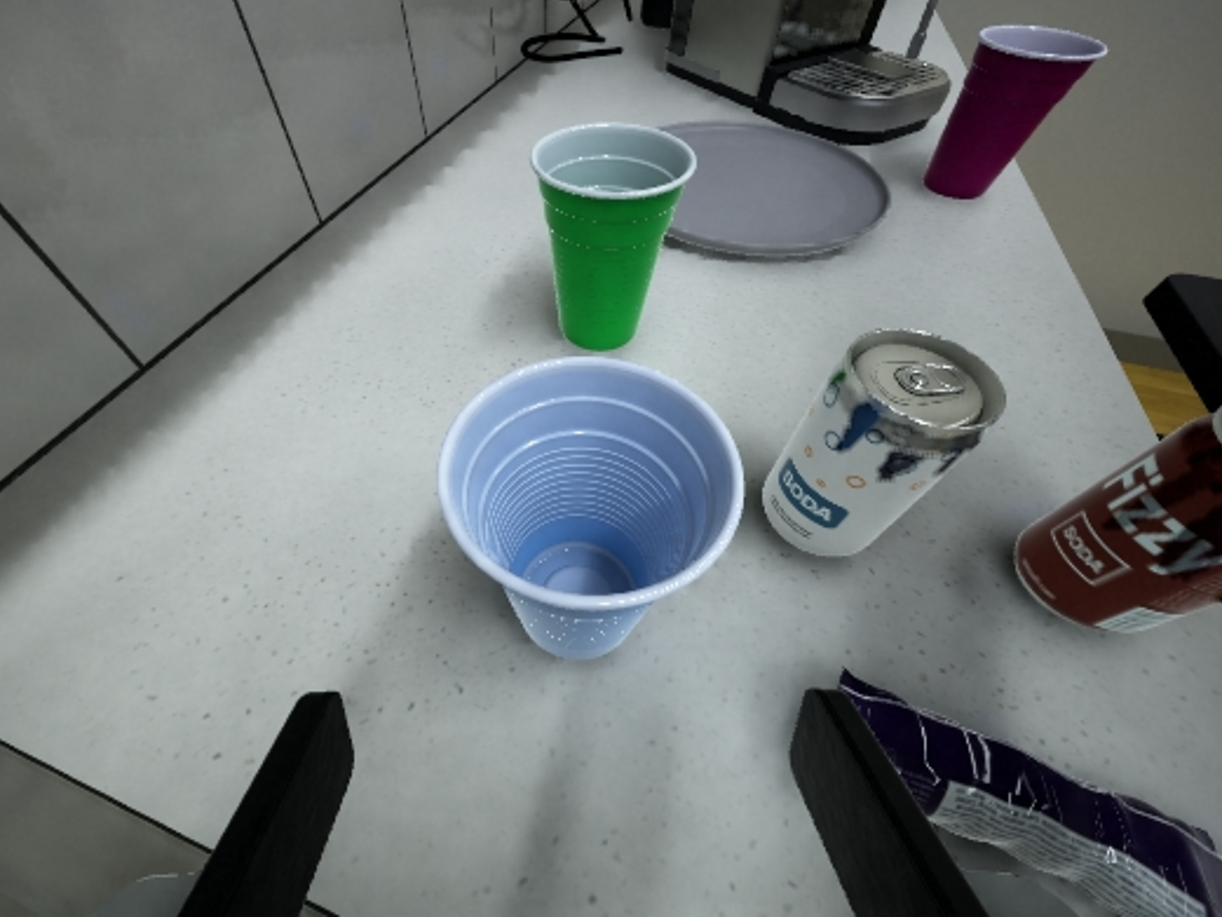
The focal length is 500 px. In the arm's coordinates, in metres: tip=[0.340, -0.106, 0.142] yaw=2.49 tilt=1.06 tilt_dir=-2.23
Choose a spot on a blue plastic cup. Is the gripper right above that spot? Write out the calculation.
Blue plastic cup: at (643, 496)
Spot straight below the gripper: (563, 747)
Offset right in the picture: about 0.034 m
Offset up in the picture: about 0.082 m
Picture right, in the arm's axes = (cos(yaw), sin(yaw)) = (cos(2.49), sin(2.49)) = (-0.795, 0.606)
Picture up, in the arm's axes = (-sin(yaw), cos(yaw)) = (-0.606, -0.795)
Move = offset right * picture right + offset up * picture up = 0.034 * (-0.795, 0.606) + 0.082 * (-0.606, -0.795) = (-0.077, -0.045) m
Goal = tip + move = (0.340, -0.106) + (-0.077, -0.045) = (0.263, -0.151) m
Length of the move = sqrt((-0.077)^2 + (-0.045)^2) = 0.089 m
Lined up (within 0.02 m)? 0.089 >= 0.02, so no
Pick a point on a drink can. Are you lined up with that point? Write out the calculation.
Drink can: at (1152, 557)
Spot straight below the gripper: (563, 747)
Offset right in the picture: about 0.226 m
Offset up in the picture: about 0.054 m
Picture right, in the arm's axes = (cos(yaw), sin(yaw)) = (cos(2.49), sin(2.49)) = (-0.795, 0.606)
Picture up, in the arm's axes = (-sin(yaw), cos(yaw)) = (-0.606, -0.795)
Move = offset right * picture right + offset up * picture up = 0.226 * (-0.795, 0.606) + 0.054 * (-0.606, -0.795) = (-0.212, 0.094) m
Goal = tip + move = (0.340, -0.106) + (-0.212, 0.094) = (0.128, -0.012) m
Length of the move = sqrt((-0.212)^2 + 0.094^2) = 0.232 m
Lined up (within 0.02 m)? 0.232 >= 0.02, so no
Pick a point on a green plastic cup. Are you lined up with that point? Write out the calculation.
Green plastic cup: at (592, 228)
Spot straight below the gripper: (563, 747)
Offset right in the picture: about 0.018 m
Offset up in the picture: about 0.229 m
Picture right, in the arm's axes = (cos(yaw), sin(yaw)) = (cos(2.49), sin(2.49)) = (-0.795, 0.606)
Picture up, in the arm's axes = (-sin(yaw), cos(yaw)) = (-0.606, -0.795)
Move = offset right * picture right + offset up * picture up = 0.018 * (-0.795, 0.606) + 0.229 * (-0.606, -0.795) = (-0.153, -0.171) m
Goal = tip + move = (0.340, -0.106) + (-0.153, -0.171) = (0.187, -0.277) m
Length of the move = sqrt((-0.153)^2 + (-0.171)^2) = 0.229 m
Lined up (within 0.02 m)? 0.229 >= 0.02, so no
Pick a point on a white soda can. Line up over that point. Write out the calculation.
White soda can: at (817, 493)
Spot straight below the gripper: (563, 747)
Offset right in the picture: about 0.113 m
Offset up in the picture: about 0.090 m
Picture right, in the arm's axes = (cos(yaw), sin(yaw)) = (cos(2.49), sin(2.49)) = (-0.795, 0.606)
Picture up, in the arm's axes = (-sin(yaw), cos(yaw)) = (-0.606, -0.795)
Move = offset right * picture right + offset up * picture up = 0.113 * (-0.795, 0.606) + 0.090 * (-0.606, -0.795) = (-0.144, -0.003) m
Goal = tip + move = (0.340, -0.106) + (-0.144, -0.003) = (0.196, -0.109) m
Length of the move = sqrt((-0.144)^2 + (-0.003)^2) = 0.144 m
Lined up before the move (within 0.02 m)? 0.144 >= 0.02, so no
